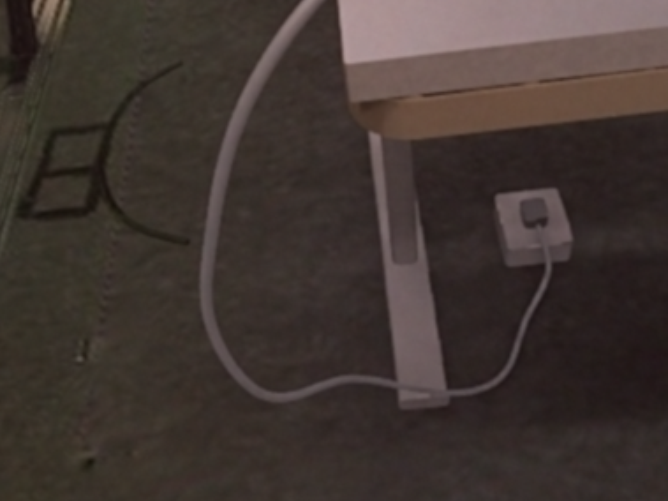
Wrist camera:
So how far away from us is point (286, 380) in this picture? 99.9 cm
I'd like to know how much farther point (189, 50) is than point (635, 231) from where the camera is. 36.3 cm
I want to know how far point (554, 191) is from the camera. 108.3 cm
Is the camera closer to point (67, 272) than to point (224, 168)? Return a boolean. false
